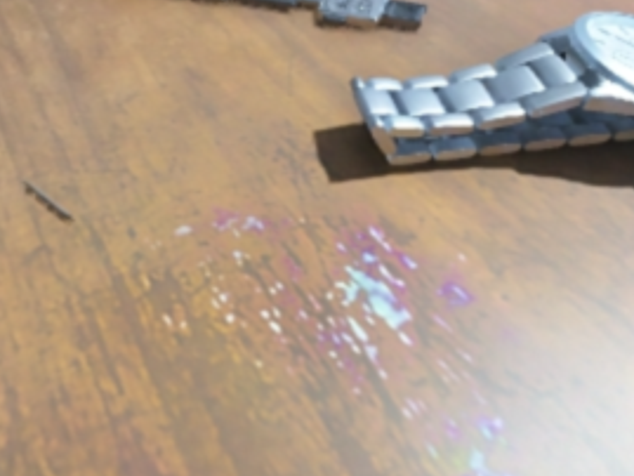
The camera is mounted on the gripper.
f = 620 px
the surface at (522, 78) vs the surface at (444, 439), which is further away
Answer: The surface at (522, 78)
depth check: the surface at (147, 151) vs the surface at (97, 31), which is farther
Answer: The surface at (97, 31)
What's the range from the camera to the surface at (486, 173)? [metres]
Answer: Approx. 0.17 m
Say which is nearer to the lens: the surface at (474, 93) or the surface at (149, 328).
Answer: The surface at (149, 328)
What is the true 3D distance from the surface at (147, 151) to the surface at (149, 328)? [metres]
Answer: Approx. 0.05 m
